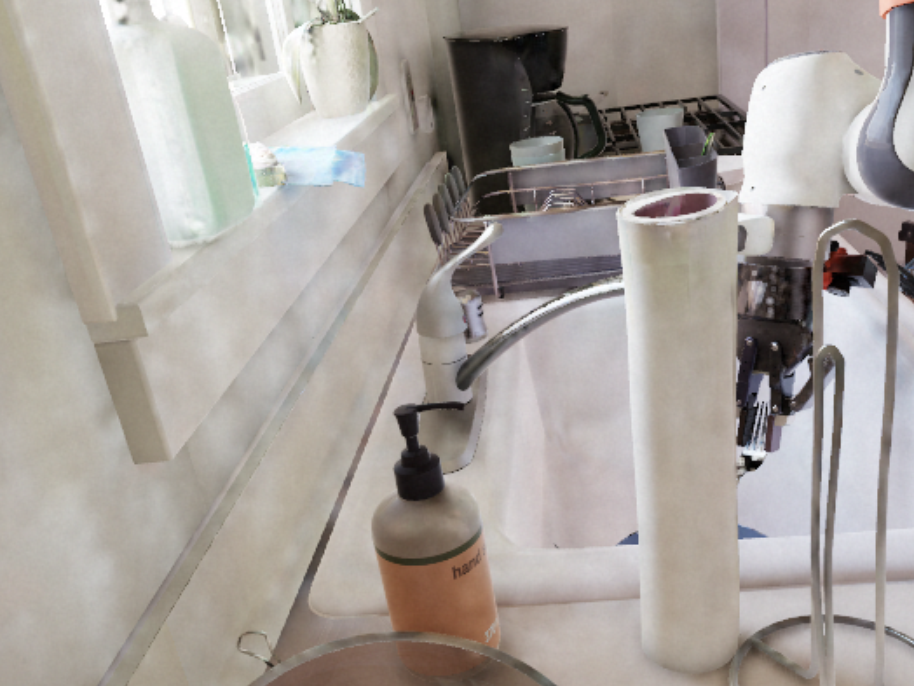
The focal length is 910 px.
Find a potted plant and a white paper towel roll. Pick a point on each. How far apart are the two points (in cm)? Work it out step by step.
Potted plant: pixel (335, 60), depth ≈ 109.5 cm
White paper towel roll: pixel (674, 461), depth ≈ 49.3 cm
Gap across the image ≈ 52.7 cm
Depth gap = 109.5 − 49.3 = 60.2 cm
Straight-line distance = √(gap across the image² + depth gap²) = √(52.7² + 60.2²) = 80.0 cm
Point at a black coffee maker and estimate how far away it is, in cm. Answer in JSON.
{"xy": [497, 112], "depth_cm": 157.4}
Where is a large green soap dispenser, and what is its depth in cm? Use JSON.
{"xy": [170, 65], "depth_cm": 55.1}
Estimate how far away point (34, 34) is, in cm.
43.6
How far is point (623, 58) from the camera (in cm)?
253.9
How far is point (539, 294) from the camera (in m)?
1.233
